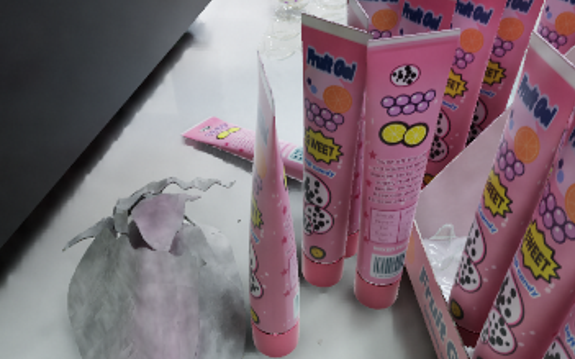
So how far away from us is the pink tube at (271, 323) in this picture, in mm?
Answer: 233
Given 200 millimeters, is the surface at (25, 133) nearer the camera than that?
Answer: no
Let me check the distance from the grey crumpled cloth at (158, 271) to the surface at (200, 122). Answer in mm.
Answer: 220
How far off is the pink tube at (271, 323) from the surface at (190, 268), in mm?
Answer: 48
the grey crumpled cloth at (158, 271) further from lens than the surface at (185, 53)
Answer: no
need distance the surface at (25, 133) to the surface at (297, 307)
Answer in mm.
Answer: 188
